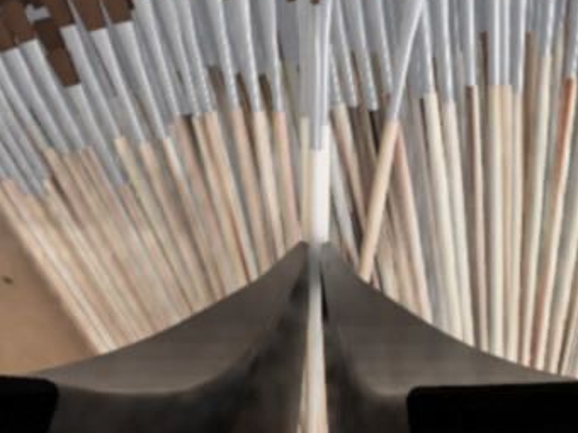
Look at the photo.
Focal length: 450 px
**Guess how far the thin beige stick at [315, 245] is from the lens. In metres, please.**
0.113

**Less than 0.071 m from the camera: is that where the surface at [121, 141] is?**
No.

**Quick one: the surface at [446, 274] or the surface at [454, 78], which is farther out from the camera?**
surface at [446, 274]

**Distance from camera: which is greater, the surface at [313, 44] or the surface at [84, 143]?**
surface at [84, 143]

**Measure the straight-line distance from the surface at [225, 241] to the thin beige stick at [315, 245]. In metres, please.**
0.039

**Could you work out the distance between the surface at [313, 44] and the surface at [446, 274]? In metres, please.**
0.082

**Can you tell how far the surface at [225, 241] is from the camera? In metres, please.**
0.142

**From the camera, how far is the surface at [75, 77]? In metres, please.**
0.123

